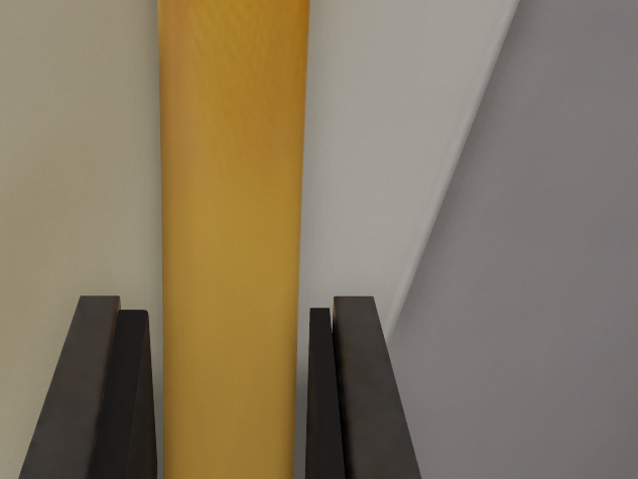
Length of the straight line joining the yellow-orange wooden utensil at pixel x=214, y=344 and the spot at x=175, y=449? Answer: 12 mm.
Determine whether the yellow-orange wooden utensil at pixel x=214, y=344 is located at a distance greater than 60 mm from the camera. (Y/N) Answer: Y.
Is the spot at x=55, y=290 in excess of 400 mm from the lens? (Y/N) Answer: N.
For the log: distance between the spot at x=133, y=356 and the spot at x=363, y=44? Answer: 70 mm.
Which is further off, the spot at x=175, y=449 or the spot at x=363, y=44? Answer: The spot at x=363, y=44.
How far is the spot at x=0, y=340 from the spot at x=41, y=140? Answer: 28 mm.
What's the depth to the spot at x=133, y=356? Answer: 112 mm.
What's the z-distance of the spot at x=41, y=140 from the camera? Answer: 162 mm.
